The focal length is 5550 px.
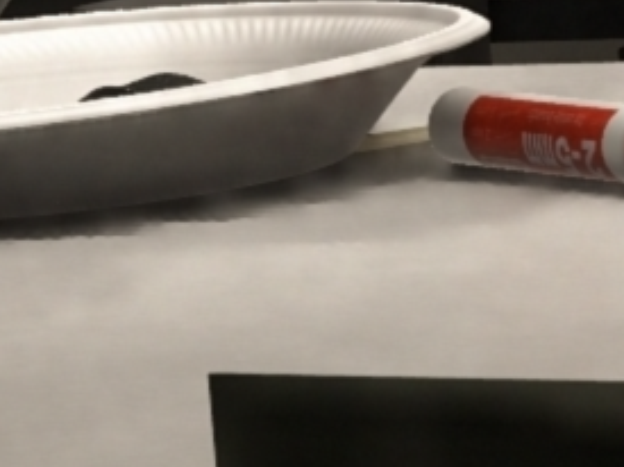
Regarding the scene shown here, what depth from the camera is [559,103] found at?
1.244 m

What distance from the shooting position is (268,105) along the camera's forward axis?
1254 millimetres

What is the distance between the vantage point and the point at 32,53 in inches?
56.14

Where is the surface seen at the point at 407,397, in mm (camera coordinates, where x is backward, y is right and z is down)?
(-779, 13, 23)

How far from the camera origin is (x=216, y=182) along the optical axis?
4.161 feet

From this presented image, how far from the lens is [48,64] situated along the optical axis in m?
1.423

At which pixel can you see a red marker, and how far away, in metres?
[525,121], 1.250 metres

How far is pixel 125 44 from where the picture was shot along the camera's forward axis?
4.672 ft

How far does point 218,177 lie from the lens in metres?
1.267

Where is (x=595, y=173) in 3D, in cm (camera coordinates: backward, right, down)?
(-122.7, 6.3, -1.3)

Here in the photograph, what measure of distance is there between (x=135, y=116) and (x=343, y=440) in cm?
45.2

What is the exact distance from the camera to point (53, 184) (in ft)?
4.100
